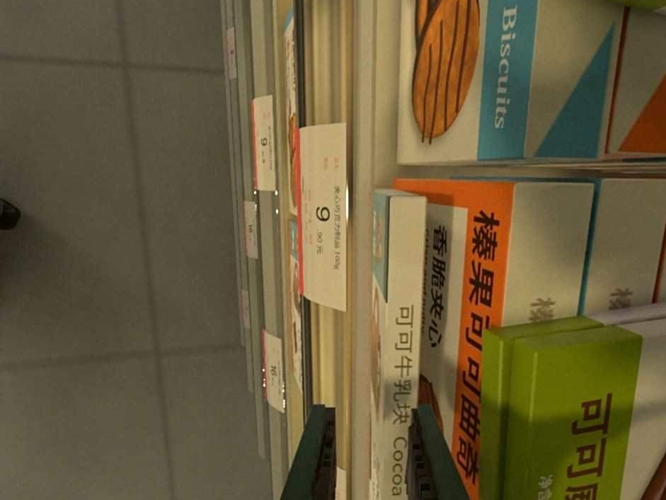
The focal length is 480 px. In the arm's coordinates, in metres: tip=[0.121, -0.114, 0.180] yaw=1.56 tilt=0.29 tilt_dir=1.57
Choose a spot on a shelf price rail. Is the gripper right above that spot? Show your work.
Shelf price rail: at (318, 7)
Spot straight below the gripper: (305, 328)
Error right in the picture ≈ 0.007 m
Error up in the picture ≈ 0.149 m
Picture right, in the arm's axes = (cos(yaw), sin(yaw)) = (cos(1.56), sin(1.56)) = (0.011, 1.000)
Picture up, in the arm's axes = (-sin(yaw), cos(yaw)) = (-1.000, 0.011)
Move = error right * picture right + error up * picture up = 0.007 * (0.011, 1.000) + 0.149 * (-1.000, 0.011) = (-0.149, 0.009) m
Goal = tip + move = (0.121, -0.114) + (-0.149, 0.009) = (-0.028, -0.105) m
Length of the move = sqrt((-0.149)^2 + 0.009^2) = 0.149 m
Lined up (within 0.02 m)? 0.149 >= 0.02, so no
